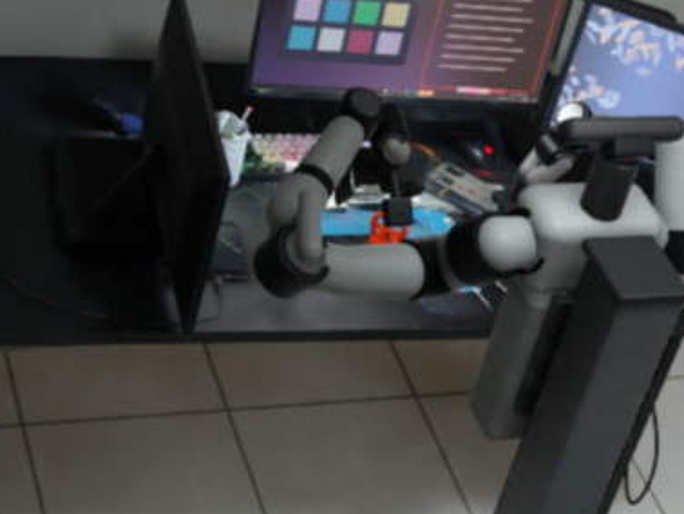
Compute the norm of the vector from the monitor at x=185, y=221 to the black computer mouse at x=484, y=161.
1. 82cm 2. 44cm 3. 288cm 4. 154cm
1.
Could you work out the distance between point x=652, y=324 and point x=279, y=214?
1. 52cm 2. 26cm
1.
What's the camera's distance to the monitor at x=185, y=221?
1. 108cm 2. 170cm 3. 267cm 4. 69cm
3.
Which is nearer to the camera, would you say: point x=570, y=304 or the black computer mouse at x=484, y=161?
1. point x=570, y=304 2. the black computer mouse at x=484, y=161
1.
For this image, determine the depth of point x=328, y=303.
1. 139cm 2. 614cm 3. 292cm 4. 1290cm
3.
